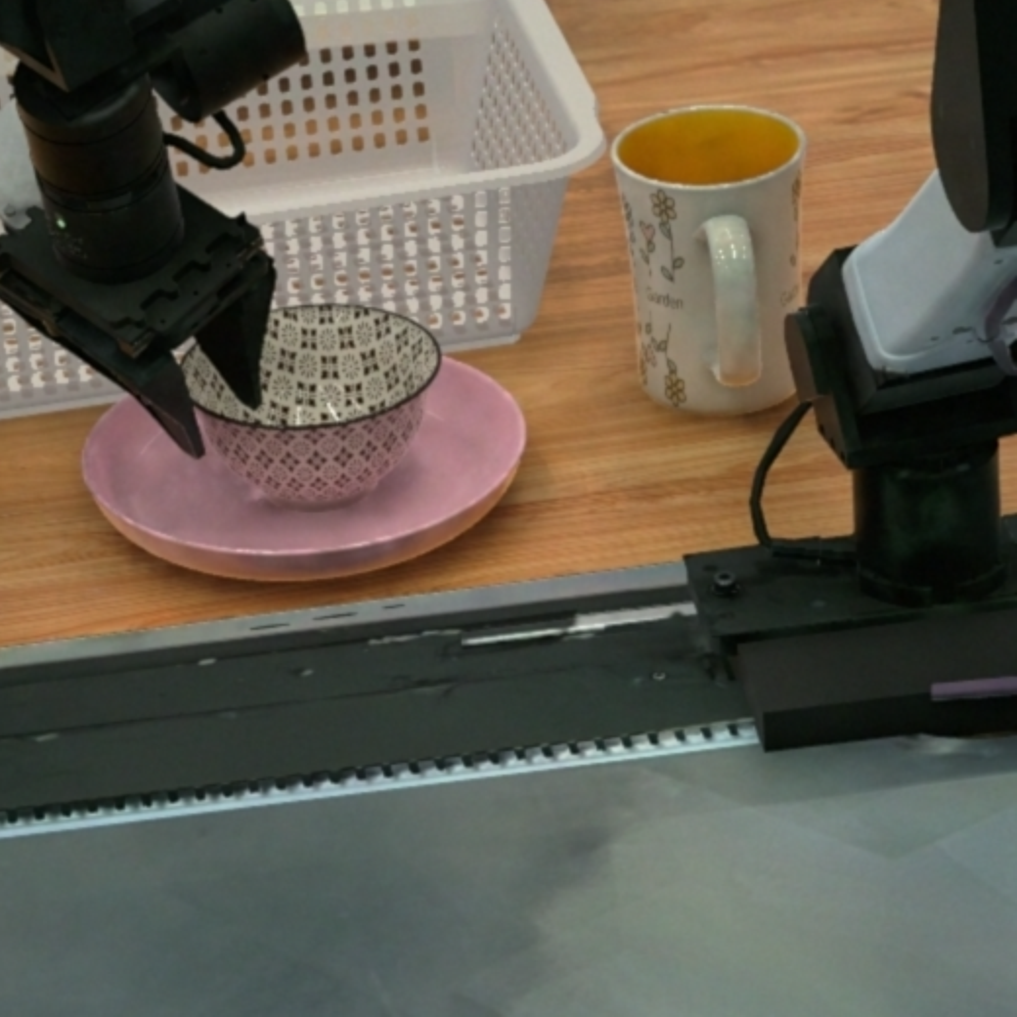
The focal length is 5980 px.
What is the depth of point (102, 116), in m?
2.480
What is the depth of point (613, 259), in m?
2.871
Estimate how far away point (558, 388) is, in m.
2.758
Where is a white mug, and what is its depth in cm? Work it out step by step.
Location: (685, 225)
Endpoints: (707, 105), (707, 416)
Size in the image = 416 - 105 = 311 px
Real size ≈ 14.3 cm
Depth = focal length * real size / size in the image = 5980 * 14.3 / 311 = 275.0 cm
